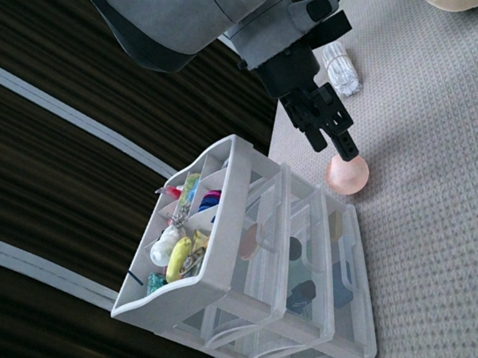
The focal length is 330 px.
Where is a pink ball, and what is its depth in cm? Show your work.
Pixel: (353, 170)
Edge pixels: (325, 173), (368, 175)
Size in the image = √((368 - 325)² + (175 - 173)²) = 43 px
Real size ≈ 6.0 cm
Distance from the camera = focal length × real size / size in the image = 330 × 6.0 / 43 = 46.0 cm
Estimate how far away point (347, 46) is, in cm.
80.1
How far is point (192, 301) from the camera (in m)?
0.302
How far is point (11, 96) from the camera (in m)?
1.017
